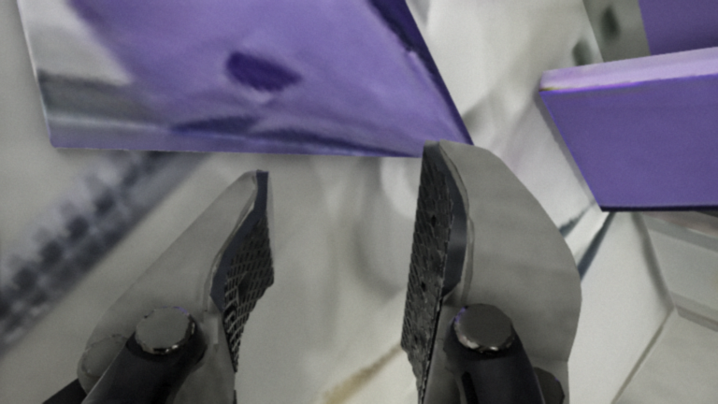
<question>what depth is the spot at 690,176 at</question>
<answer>8 inches</answer>
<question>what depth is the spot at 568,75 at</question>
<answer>8 inches</answer>
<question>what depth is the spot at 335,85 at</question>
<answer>6 inches</answer>
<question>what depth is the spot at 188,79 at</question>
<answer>5 inches</answer>
